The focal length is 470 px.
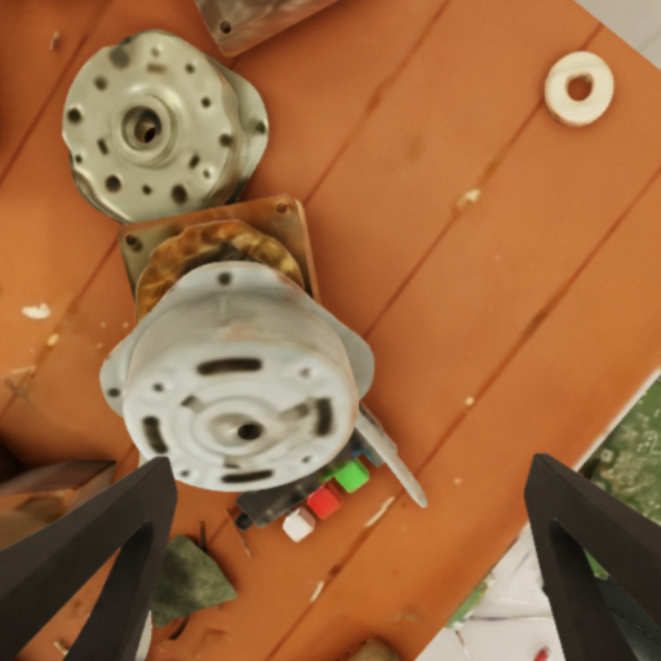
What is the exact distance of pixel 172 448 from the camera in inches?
6.77

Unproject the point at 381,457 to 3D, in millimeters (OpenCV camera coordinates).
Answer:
(24, 61, 221)

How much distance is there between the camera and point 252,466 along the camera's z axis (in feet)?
0.602

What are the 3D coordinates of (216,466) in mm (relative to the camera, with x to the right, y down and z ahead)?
(-44, 53, 181)

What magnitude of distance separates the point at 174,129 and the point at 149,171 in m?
0.020

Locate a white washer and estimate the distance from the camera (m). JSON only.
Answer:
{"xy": [568, 107], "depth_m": 0.212}

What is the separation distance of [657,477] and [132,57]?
628mm

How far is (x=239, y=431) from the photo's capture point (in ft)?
0.567

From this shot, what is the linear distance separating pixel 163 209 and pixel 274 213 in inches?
2.01

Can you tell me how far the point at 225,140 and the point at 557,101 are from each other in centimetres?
14.5

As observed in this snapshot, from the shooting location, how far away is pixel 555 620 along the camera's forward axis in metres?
0.094

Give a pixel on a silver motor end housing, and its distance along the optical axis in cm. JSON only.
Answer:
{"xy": [146, 67], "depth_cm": 20.0}

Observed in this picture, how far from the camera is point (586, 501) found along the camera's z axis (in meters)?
0.083

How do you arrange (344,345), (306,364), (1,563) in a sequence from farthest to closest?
(344,345) > (306,364) > (1,563)

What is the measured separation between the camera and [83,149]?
205mm

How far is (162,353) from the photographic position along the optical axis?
148 mm

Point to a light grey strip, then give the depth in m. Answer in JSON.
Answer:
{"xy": [380, 440], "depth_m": 0.212}

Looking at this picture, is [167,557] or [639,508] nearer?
[167,557]

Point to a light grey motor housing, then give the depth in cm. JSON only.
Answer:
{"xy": [213, 351], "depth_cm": 14.7}

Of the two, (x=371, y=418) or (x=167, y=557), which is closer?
(x=371, y=418)

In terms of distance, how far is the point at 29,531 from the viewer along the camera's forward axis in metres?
0.200
